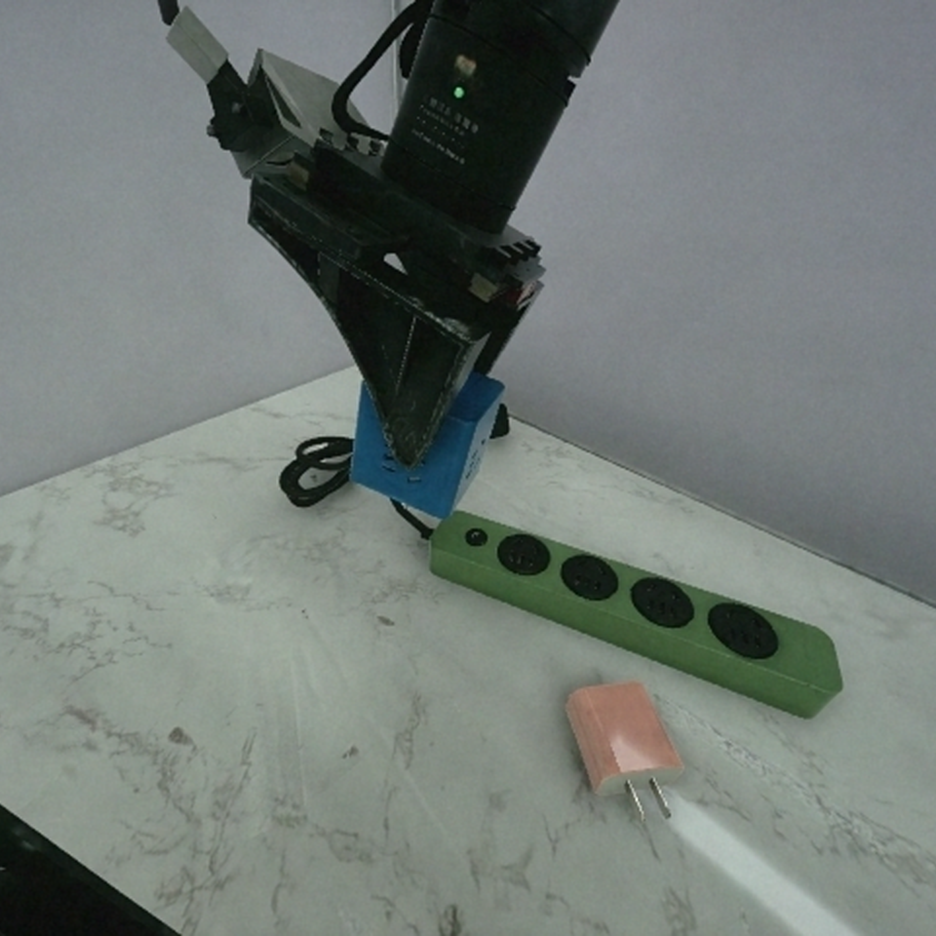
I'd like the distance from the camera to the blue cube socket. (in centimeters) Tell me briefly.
Its depth is about 23.4 cm.

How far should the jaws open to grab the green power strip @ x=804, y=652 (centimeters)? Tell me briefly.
The green power strip @ x=804, y=652: about 5.3 cm.

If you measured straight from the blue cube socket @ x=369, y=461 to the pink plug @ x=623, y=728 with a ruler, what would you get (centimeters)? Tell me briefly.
Best guess: 18.6 cm.

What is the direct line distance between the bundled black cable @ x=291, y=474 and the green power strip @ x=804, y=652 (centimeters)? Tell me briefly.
About 37.5 cm, straight-line.

